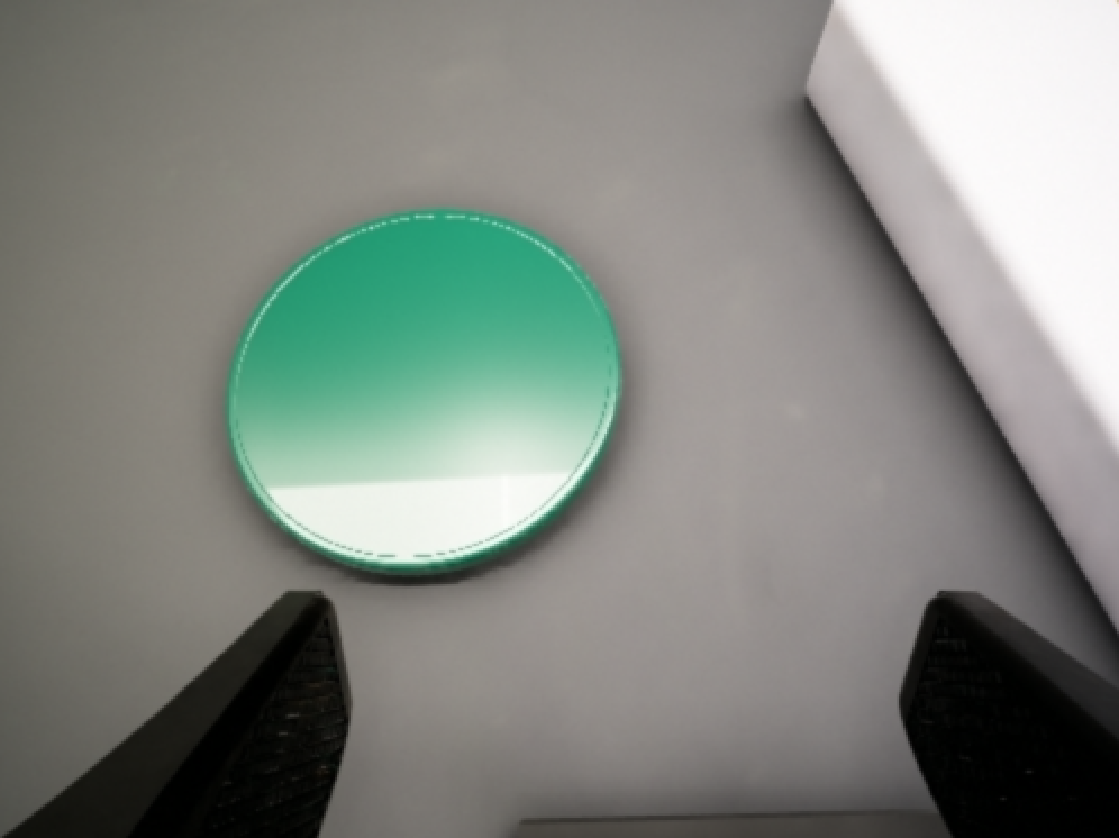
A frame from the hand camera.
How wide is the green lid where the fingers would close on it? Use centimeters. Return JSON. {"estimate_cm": 8.5}
